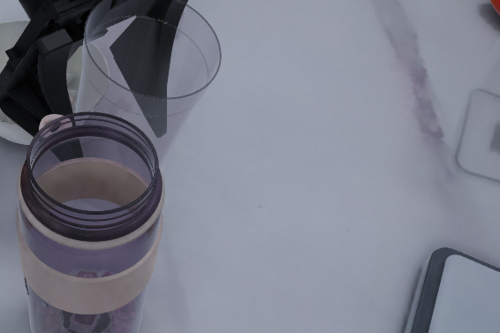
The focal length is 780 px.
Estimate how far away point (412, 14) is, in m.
0.787
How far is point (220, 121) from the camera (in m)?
0.678
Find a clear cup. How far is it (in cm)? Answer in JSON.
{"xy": [138, 70], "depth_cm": 54.4}
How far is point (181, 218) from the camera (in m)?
0.617
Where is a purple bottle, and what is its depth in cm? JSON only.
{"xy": [117, 229], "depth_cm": 39.1}
